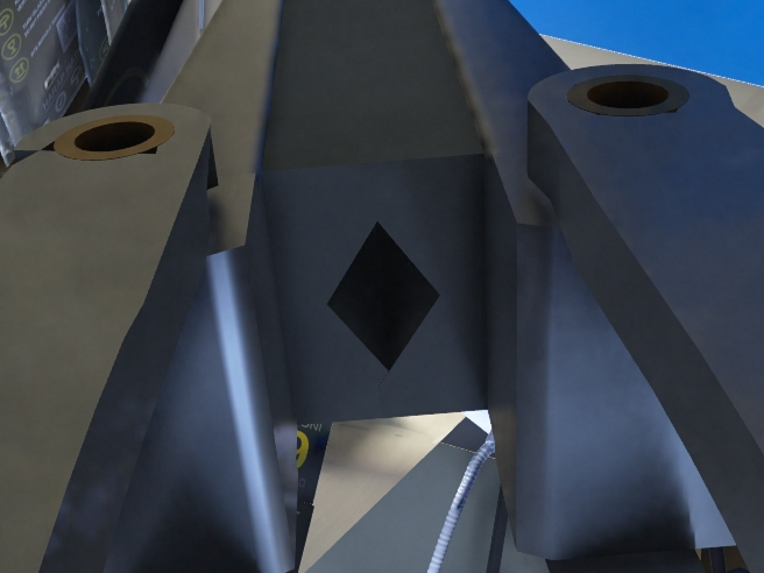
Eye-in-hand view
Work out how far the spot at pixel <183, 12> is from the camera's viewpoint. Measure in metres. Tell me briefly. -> Depth: 0.172 m.
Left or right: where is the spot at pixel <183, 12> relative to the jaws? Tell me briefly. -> Left, I think.
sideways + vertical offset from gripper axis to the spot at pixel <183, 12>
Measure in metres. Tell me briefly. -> Go 0.028 m left and 0.012 m down.
